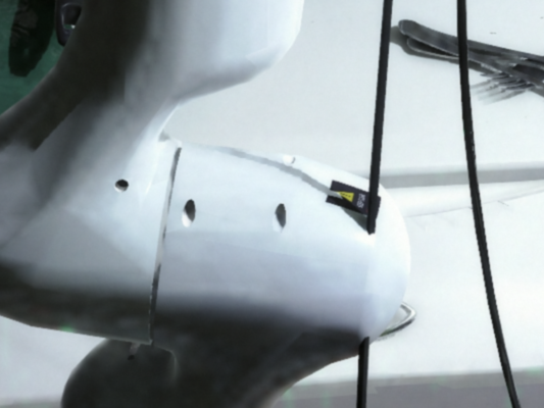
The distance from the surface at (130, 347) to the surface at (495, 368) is 0.4 m.
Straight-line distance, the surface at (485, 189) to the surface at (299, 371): 0.5 m.
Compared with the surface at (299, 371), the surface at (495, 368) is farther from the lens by 0.4 m.
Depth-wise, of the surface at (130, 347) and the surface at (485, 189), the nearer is the surface at (130, 347).
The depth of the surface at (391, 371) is 1.9 m.
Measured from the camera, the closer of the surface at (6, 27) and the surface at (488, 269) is the surface at (488, 269).
